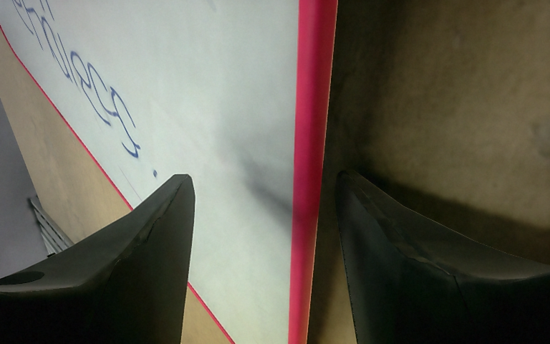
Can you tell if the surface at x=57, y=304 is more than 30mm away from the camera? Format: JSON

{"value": true}

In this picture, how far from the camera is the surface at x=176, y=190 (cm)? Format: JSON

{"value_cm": 12.7}

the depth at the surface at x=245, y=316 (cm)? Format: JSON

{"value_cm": 22.9}

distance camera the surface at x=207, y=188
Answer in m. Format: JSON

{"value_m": 0.188}

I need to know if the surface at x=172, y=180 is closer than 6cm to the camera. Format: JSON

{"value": false}

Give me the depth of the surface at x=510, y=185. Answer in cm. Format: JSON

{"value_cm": 11.1}

